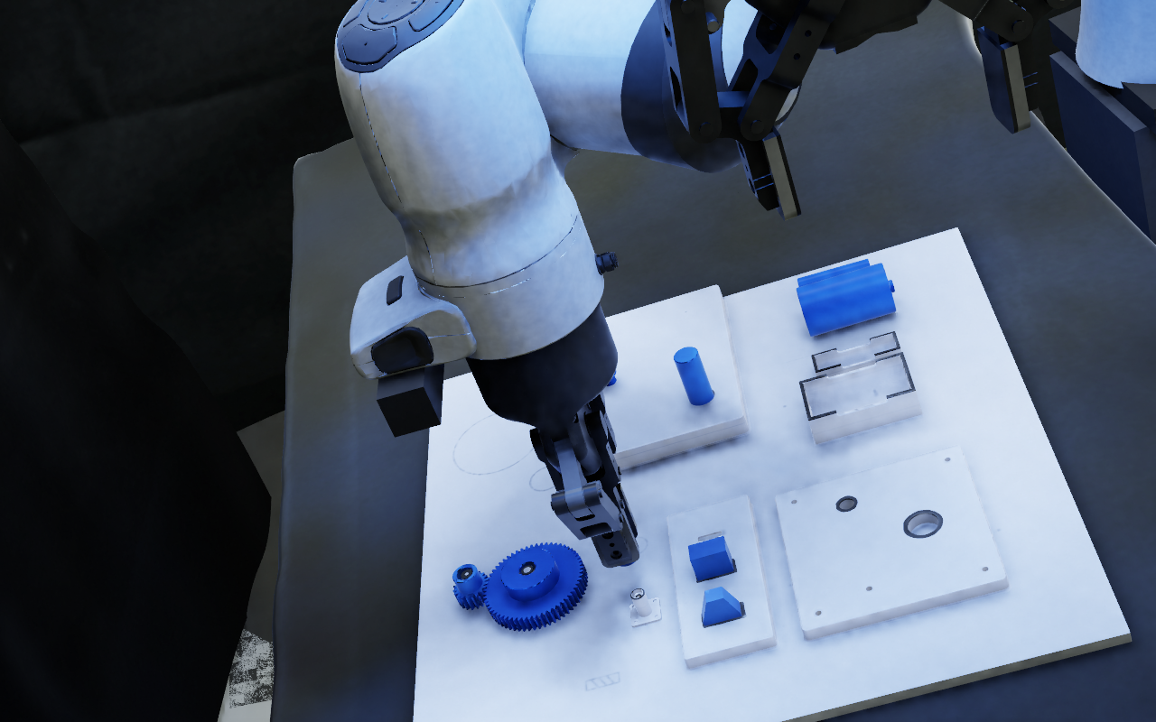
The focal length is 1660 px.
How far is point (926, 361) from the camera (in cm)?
102.9
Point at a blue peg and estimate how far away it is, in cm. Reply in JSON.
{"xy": [690, 375], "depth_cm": 103.2}
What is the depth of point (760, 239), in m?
1.206
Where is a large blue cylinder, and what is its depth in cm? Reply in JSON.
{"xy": [834, 308], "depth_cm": 106.2}
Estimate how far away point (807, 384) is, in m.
1.020
